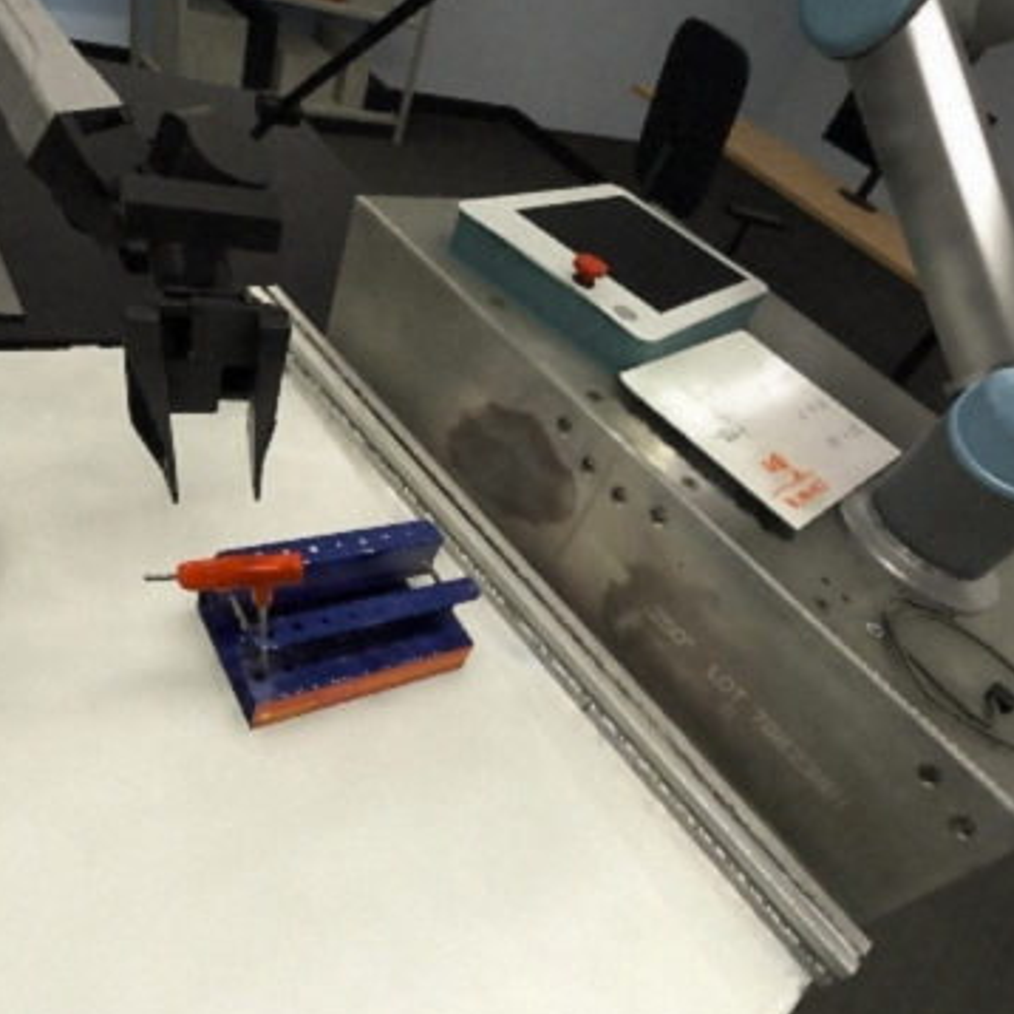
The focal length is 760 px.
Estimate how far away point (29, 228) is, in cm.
97.4
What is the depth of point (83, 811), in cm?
48.1
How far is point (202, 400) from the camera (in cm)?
54.9
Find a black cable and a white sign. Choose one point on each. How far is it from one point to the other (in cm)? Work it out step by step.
Black cable: pixel (1001, 698), depth: about 54.7 cm
White sign: pixel (720, 380), depth: about 69.9 cm
Difference across the image: about 31.4 cm
Depth difference = 69.9 - 54.7 = 15.2 cm
Total distance = sqrt(difference across the image^2 + depth difference^2) = sqrt(31.4^2 + 15.2^2) = 34.9 cm
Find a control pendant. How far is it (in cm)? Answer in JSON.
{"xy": [647, 304], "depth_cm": 70.7}
